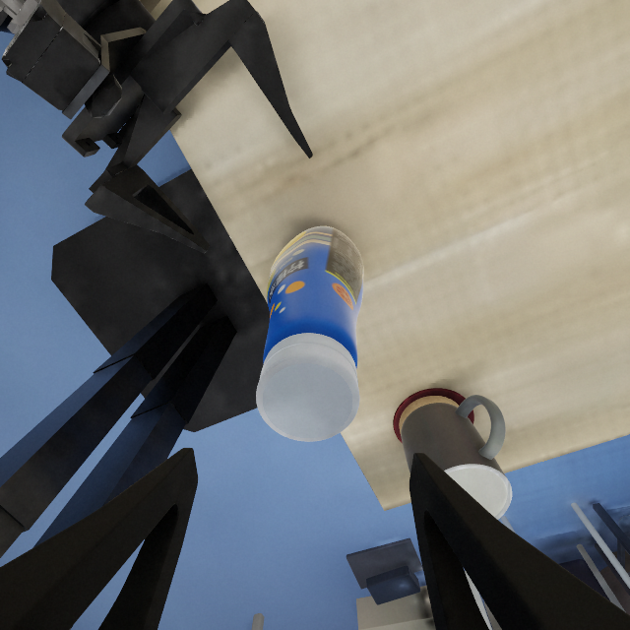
* **distance between the surface at (4, 525) and the dark red round coaster seen at (398, 412):** 14.9 inches
* **distance between the surface at (104, 416) and the surface at (280, 414):** 15.5 inches
* **distance between the surface at (480, 629) and the surface at (233, 385):** 36.4 inches
* **distance between the surface at (127, 157) and the surface at (208, 333):** 23.5 inches
* **the surface at (104, 416) camera range:** 17.0 inches
* **the dark red round coaster seen at (398, 412) depth from viewpoint:** 15.6 inches
* **the surface at (233, 385) distance to camera:** 37.7 inches
* **camera distance the surface at (4, 525) minus the surface at (280, 414):** 6.4 inches
